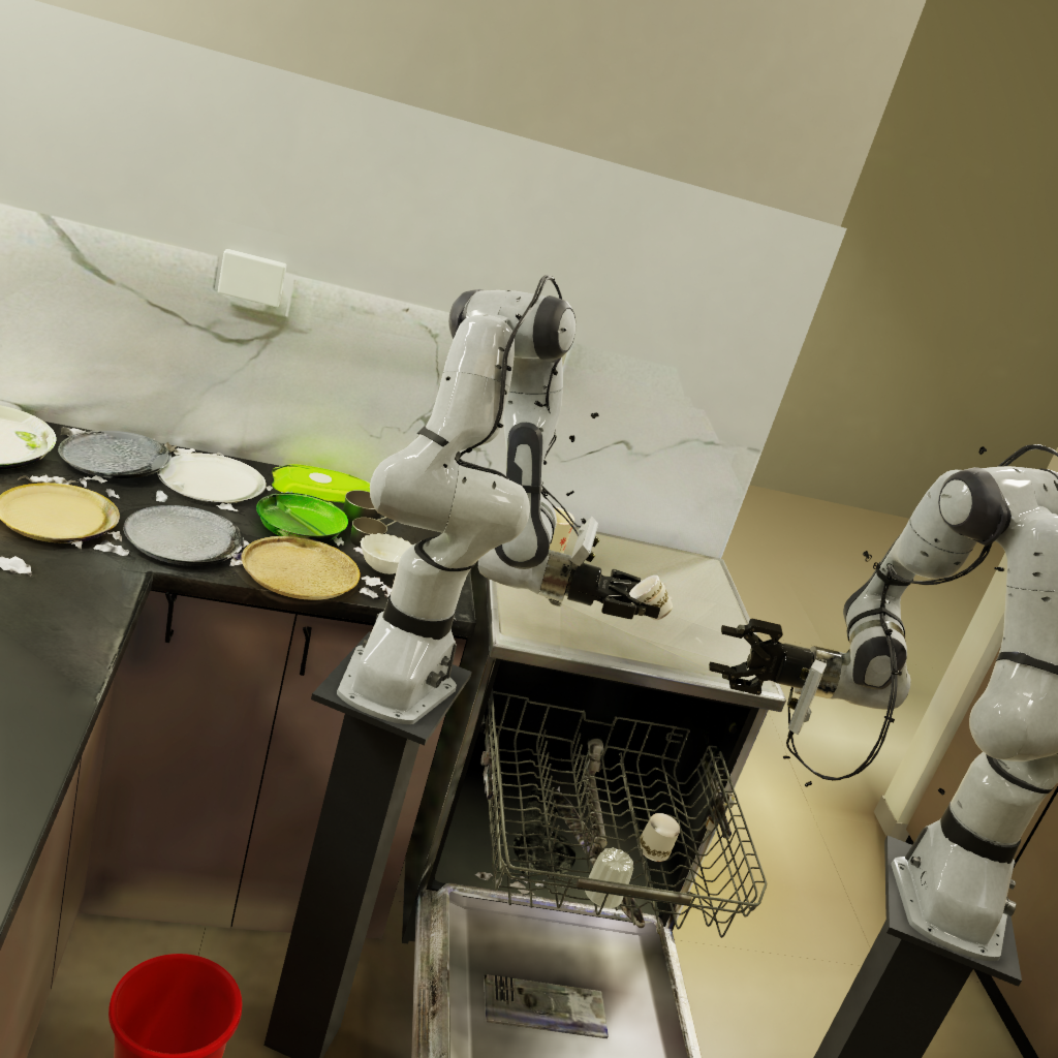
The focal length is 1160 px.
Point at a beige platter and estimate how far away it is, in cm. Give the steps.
Location: (298, 577)
Opposite edges: (241, 556), (358, 579)
Size in pixels = sqrt((358 - 241)^2 + (579 - 556)^2) = 119 px
Actual size: about 22.2 cm
Distance from the camera = focal length * actual size / size in pixels = 1160 * 22.2 / 119 = 216.4 cm
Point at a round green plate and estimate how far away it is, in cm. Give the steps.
Location: (317, 516)
Opposite edges: (256, 509), (348, 523)
Size in pixels = sqrt((348 - 256)^2 + (523 - 509)^2) = 93 px
Actual size: about 18.7 cm
Distance from the camera = focal length * actual size / size in pixels = 1160 * 18.7 / 93 = 233.2 cm
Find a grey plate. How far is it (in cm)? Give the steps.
Location: (196, 538)
Opposite edges: (124, 529), (243, 542)
Size in pixels = sqrt((243 - 124)^2 + (542 - 529)^2) = 120 px
Actual size: about 21.9 cm
Distance from the camera = focal length * actual size / size in pixels = 1160 * 21.9 / 120 = 211.7 cm
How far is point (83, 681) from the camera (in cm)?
175.2
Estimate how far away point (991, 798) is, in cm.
172.5
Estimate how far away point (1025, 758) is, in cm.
164.8
